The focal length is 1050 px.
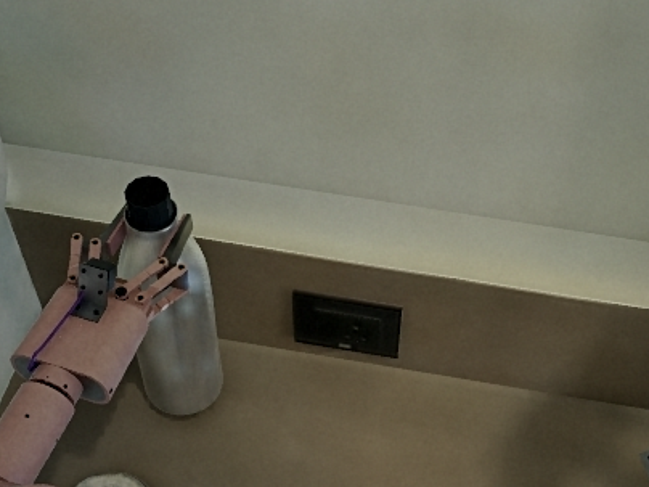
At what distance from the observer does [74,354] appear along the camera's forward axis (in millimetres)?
870

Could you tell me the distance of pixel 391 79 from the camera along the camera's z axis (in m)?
0.956

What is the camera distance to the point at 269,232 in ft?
3.665

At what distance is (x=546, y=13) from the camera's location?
0.869m

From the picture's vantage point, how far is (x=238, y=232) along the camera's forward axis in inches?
44.16

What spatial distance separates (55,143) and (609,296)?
59.5cm

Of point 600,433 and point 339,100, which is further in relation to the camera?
point 600,433

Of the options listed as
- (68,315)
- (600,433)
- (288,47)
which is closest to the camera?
(68,315)

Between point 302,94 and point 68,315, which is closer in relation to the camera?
point 68,315

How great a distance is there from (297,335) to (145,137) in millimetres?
290

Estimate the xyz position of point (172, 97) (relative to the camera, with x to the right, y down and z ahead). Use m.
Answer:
(-0.145, -0.140, 1.030)

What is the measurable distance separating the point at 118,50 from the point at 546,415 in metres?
0.615

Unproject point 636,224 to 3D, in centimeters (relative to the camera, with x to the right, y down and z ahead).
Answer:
(30.7, -1.9, 102.7)

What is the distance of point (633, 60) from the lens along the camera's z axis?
0.885 m

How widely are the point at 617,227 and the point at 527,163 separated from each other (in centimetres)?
12.1

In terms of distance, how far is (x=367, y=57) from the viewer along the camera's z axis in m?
0.943

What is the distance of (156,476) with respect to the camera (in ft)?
3.756

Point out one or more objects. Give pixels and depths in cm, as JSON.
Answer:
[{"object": "black wall socket", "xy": [375, 317], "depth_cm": 115.4}]
